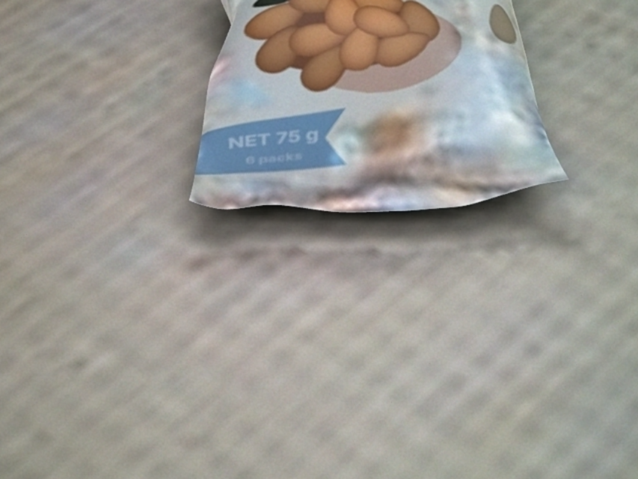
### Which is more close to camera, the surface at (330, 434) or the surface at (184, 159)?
the surface at (330, 434)

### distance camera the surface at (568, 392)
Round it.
43 cm

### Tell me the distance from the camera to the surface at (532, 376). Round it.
44 cm

